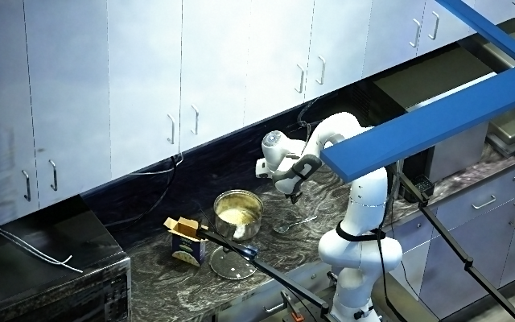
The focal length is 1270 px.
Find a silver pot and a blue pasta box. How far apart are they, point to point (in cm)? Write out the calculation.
Silver pot: at (233, 196), depth ~ 449.1 cm
Blue pasta box: at (181, 237), depth ~ 427.7 cm
Offset in the image plane ~ 21.7 cm
Depth offset = 449.1 - 427.7 = 21.4 cm
Distance = sqrt(offset in the image plane**2 + depth offset**2) = sqrt(21.7**2 + 21.4**2) = 30.5 cm
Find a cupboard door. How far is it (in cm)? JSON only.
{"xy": [153, 131], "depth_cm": 393.7}
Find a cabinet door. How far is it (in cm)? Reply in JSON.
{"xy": [76, 151], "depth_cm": 378.8}
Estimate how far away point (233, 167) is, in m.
4.719
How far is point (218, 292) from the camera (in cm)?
424.6
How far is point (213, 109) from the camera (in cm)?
404.3
